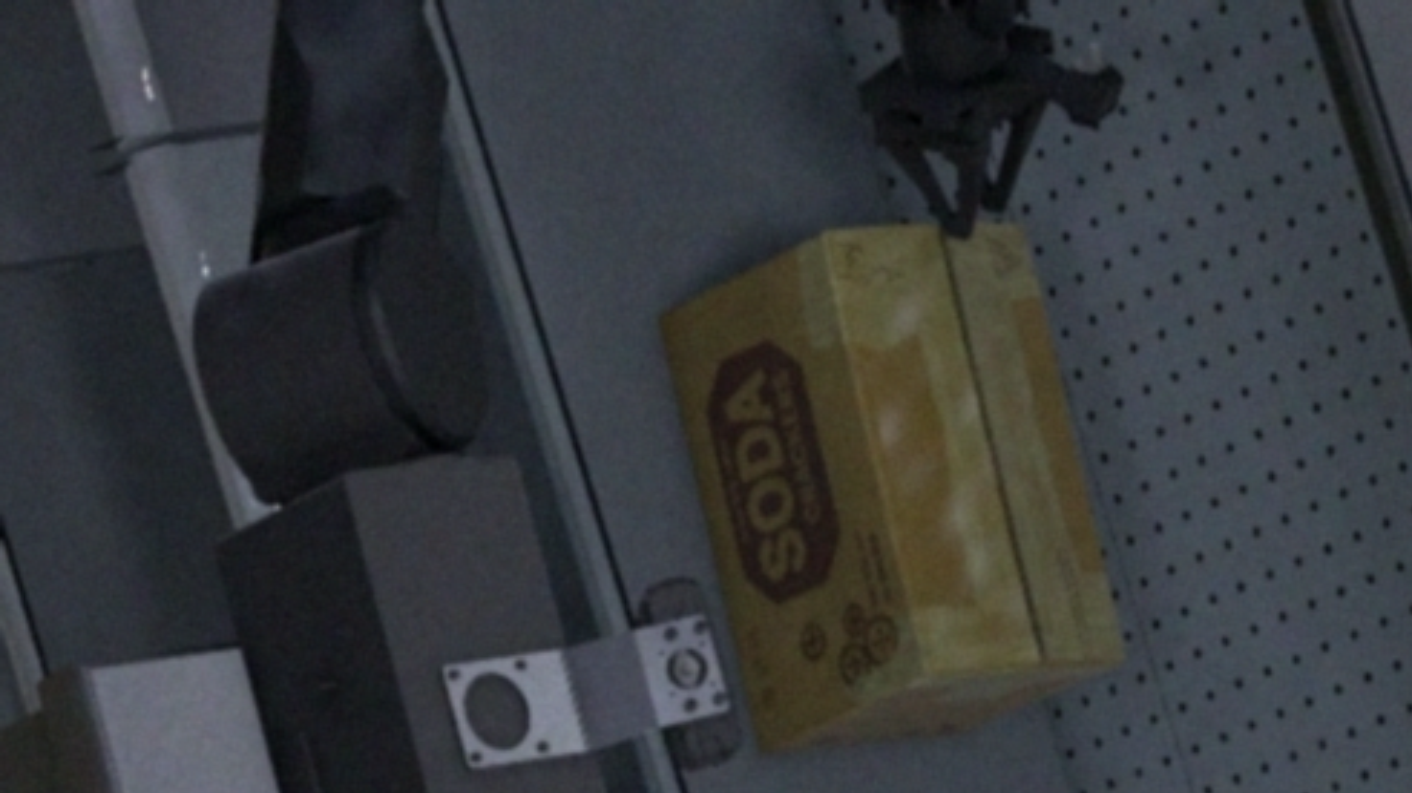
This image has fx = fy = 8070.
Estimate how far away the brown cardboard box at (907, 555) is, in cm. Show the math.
Physical size ≈ 30.4 cm
Opposite edges: (831, 230), (949, 735)
Size in the image = sqrt((949 - 831)^2 + (735 - 230)^2) = 519 px
Distance = focal length * physical size / size in the image = 8070 * 30.4 / 519 = 472.7 cm
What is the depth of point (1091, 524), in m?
4.496
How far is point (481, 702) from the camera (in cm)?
397.4
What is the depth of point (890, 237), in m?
4.448
